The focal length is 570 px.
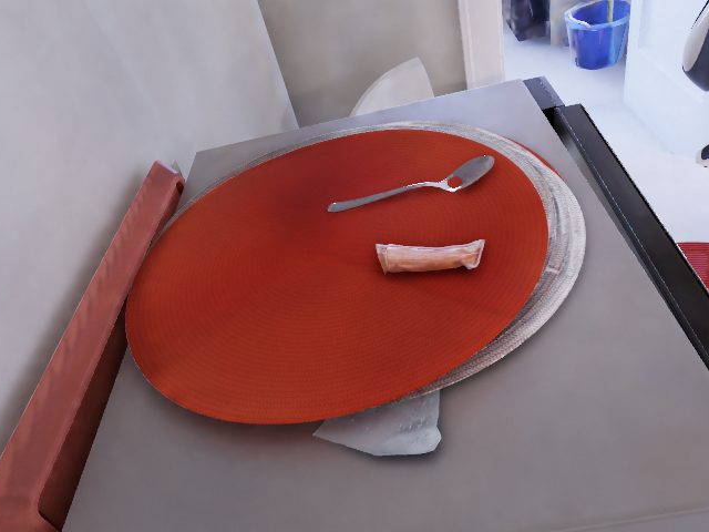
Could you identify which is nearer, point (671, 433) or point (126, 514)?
point (671, 433)

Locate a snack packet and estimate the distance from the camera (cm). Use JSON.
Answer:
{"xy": [431, 256], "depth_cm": 45.5}

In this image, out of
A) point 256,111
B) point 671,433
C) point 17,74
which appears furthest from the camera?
point 256,111

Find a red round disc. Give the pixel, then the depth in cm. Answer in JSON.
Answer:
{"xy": [283, 272], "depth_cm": 50.4}

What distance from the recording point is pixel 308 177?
613mm

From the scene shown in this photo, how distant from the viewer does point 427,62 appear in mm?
1515

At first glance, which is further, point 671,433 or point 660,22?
point 660,22

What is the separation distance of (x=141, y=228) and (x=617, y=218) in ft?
1.498

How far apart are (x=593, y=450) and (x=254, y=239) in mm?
349

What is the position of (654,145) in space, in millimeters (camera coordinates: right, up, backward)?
(1191, 478, -2231)

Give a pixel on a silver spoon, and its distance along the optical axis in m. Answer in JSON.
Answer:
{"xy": [480, 167], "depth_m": 0.532}

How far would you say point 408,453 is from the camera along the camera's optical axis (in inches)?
13.84

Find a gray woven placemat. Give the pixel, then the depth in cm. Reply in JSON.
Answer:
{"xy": [229, 174], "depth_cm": 66.2}

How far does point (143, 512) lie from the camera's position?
0.373 metres

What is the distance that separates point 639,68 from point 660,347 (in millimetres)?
2302

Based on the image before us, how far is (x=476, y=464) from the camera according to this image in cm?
34.2

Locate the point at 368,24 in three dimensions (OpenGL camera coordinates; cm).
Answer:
(3.6, 61.3, -145.3)

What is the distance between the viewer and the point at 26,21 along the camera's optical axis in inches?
21.30

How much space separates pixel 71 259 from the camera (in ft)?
1.790

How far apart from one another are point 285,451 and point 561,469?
17.5 cm

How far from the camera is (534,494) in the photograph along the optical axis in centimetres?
32.1
